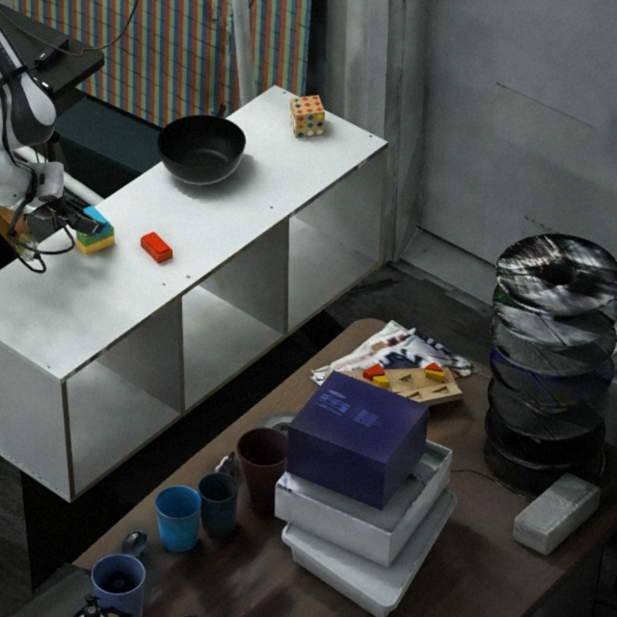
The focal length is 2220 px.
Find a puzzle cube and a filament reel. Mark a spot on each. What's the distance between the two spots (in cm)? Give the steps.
Puzzle cube: pixel (300, 119), depth ≈ 437.0 cm
Filament reel: pixel (546, 388), depth ≈ 365.4 cm
Gap in the image plane ≈ 61.1 cm
Depth gap = 437.0 - 365.4 = 71.6 cm
Total distance = √(gap in the image plane² + depth gap²) = √(61.1² + 71.6²) = 94.1 cm
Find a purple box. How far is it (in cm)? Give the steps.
Position in the image: (380, 427)
Opposite edges: (297, 414), (417, 463)
Span in pixels = √((417 - 297)² + (463 - 414)²) = 130 px
Physical span ≈ 21.9 cm
Depth = focal length · physical span / span in pixels = 2220 · 21.9 / 130 = 374.0 cm
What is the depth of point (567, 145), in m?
4.911
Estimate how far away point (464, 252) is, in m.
5.344
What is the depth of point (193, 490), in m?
3.674
